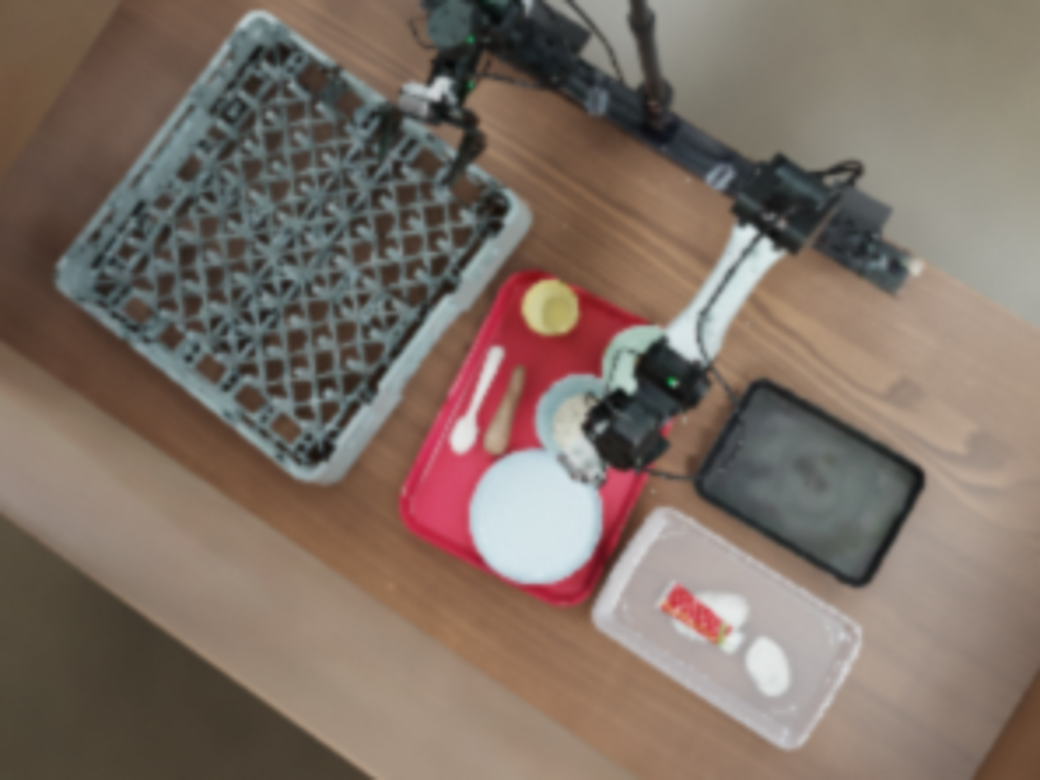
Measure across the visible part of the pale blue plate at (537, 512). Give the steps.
Physical span ~ 18.4 cm
Opposite edges: (480, 480), (586, 559)
Span in the image = sqrt((586 - 480)**2 + (559 - 480)**2) = 132 px
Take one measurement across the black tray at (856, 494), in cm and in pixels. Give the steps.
Physical span ~ 19.3 cm
Opposite edges: (775, 541), (846, 420)
Span in the image = sqrt((846 - 775)**2 + (541 - 420)**2) = 140 px
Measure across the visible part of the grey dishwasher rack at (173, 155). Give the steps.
Physical span ~ 51.4 cm
Opposite edges: (151, 145), (427, 352)
Span in the image = sqrt((427 - 151)**2 + (352 - 145)**2) = 345 px
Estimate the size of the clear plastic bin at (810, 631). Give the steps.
Physical span ~ 32.7 cm
Opposite edges: (620, 561), (832, 693)
Span in the image = sqrt((832 - 620)**2 + (693 - 561)**2) = 250 px
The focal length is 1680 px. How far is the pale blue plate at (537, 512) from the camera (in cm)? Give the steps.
Distance from the camera = focal length * physical span / span in the image = 1680 * 18.4 / 132 = 234.2 cm
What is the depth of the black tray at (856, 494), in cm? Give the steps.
Distance from the camera = focal length * physical span / span in the image = 1680 * 19.3 / 140 = 231.6 cm
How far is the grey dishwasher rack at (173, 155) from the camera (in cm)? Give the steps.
Distance from the camera = focal length * physical span / span in the image = 1680 * 51.4 / 345 = 250.3 cm
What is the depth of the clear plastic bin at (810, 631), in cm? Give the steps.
Distance from the camera = focal length * physical span / span in the image = 1680 * 32.7 / 250 = 219.7 cm
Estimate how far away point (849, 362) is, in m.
2.317
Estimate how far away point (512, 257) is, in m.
2.399
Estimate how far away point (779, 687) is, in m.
2.242
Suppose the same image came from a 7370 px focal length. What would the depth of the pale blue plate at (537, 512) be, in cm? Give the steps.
Distance from the camera = focal length * physical span / span in the image = 7370 * 18.4 / 132 = 1027.3 cm
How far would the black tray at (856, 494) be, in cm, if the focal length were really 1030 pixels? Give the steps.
Distance from the camera = focal length * physical span / span in the image = 1030 * 19.3 / 140 = 142.0 cm
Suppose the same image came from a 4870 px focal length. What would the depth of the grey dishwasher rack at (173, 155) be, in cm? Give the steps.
Distance from the camera = focal length * physical span / span in the image = 4870 * 51.4 / 345 = 725.6 cm
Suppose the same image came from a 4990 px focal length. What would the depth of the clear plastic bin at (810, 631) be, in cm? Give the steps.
Distance from the camera = focal length * physical span / span in the image = 4990 * 32.7 / 250 = 652.7 cm
